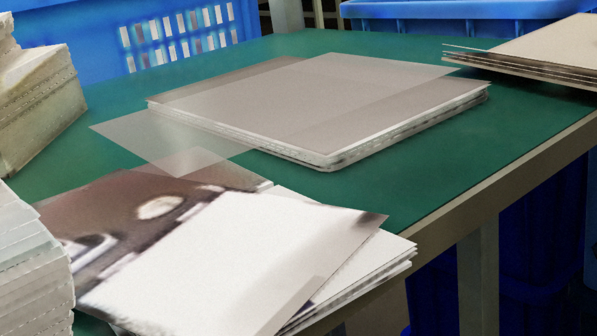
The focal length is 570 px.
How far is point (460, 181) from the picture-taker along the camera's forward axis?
1.022 ft

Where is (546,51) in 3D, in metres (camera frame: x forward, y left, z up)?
(0.488, -0.211, 0.099)

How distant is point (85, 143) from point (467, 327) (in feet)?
1.689

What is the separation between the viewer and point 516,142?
34.9cm

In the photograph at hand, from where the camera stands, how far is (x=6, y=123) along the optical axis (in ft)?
1.401

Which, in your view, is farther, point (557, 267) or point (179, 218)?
point (557, 267)

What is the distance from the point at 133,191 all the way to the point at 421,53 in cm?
37.0

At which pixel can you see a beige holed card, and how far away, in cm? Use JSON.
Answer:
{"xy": [577, 43], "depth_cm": 48.7}

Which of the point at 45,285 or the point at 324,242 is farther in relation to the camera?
the point at 324,242

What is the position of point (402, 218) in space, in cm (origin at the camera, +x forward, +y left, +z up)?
(28.3, -5.1, -2.5)

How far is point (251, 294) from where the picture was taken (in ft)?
0.737

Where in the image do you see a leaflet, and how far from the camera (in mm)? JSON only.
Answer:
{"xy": [188, 284], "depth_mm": 238}

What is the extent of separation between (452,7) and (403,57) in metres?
0.115

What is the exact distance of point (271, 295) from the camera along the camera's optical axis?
22.2 centimetres

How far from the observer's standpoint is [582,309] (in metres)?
0.656

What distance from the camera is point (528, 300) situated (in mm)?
762

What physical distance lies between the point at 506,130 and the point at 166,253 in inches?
9.06

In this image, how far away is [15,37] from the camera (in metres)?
0.731

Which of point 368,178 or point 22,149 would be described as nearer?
point 368,178
